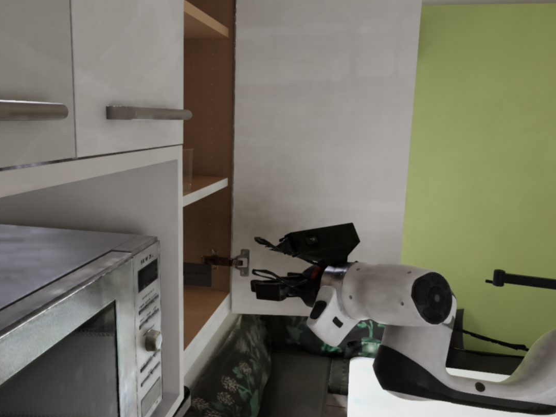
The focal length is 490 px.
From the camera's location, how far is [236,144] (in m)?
1.092

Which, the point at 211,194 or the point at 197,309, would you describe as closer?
the point at 197,309

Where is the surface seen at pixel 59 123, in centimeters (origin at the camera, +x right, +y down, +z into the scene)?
(-19.2, -7.5, 42.6)

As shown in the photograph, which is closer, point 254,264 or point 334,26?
point 334,26

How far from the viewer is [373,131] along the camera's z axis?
109.0 cm

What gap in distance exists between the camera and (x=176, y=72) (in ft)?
2.255

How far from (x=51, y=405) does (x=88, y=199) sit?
36.8 centimetres

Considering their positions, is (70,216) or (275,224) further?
(275,224)

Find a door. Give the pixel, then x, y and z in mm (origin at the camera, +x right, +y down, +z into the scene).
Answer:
(110, 73), at (-175, -141, 508)

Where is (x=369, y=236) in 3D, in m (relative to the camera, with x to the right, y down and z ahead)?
(0.209, 0.065, 1.134)

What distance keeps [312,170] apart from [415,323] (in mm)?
516

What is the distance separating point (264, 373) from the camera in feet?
8.081

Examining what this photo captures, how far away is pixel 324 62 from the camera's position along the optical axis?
3.483 ft

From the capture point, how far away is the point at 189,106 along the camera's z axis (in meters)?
1.103

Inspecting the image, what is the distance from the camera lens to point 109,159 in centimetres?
51.7

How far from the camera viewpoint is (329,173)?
1.106 meters

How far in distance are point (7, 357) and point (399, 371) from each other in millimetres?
505

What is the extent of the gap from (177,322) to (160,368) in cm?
7.4
